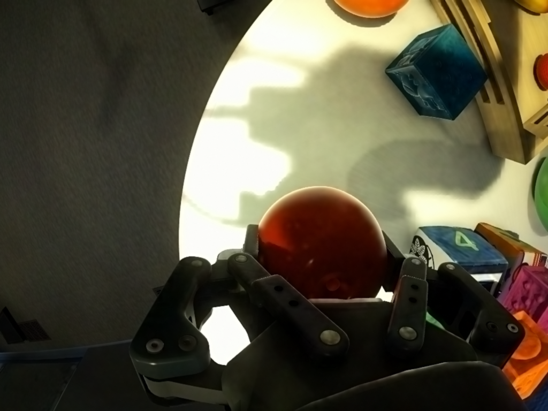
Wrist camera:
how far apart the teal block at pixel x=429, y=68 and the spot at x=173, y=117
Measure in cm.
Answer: Just about 124.2 centimetres.
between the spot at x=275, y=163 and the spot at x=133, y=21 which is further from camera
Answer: The spot at x=133, y=21 is the farther one.
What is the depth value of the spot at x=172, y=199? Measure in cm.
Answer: 135.4 centimetres or so.
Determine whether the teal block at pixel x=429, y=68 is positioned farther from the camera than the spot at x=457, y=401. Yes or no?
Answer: yes
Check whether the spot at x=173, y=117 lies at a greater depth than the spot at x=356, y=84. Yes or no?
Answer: yes
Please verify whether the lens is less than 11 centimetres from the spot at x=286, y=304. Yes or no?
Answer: yes
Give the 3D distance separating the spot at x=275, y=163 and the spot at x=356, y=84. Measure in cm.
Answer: Around 9.8 centimetres, point to point.
